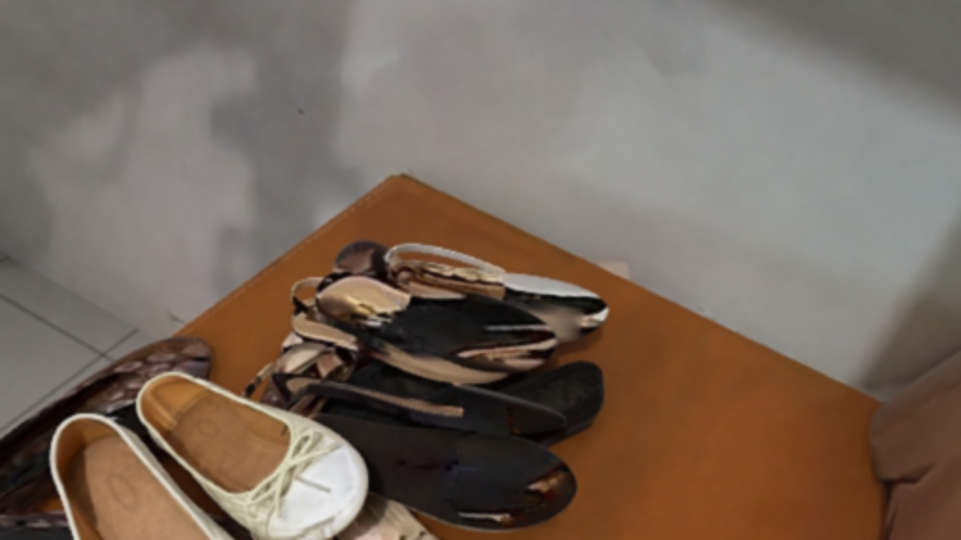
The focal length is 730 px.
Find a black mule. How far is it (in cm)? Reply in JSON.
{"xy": [508, 480], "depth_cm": 58.6}
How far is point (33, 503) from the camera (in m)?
0.573
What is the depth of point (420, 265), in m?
0.755
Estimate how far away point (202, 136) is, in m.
1.100
